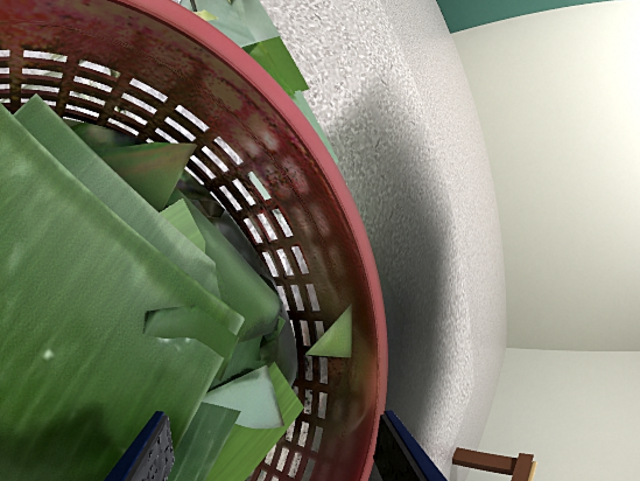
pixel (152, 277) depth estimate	0.161m
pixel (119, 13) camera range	0.103m
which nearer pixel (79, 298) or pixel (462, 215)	Pixel (79, 298)
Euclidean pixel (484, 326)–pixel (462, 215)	0.790m
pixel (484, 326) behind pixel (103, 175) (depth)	1.579m
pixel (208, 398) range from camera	0.182m
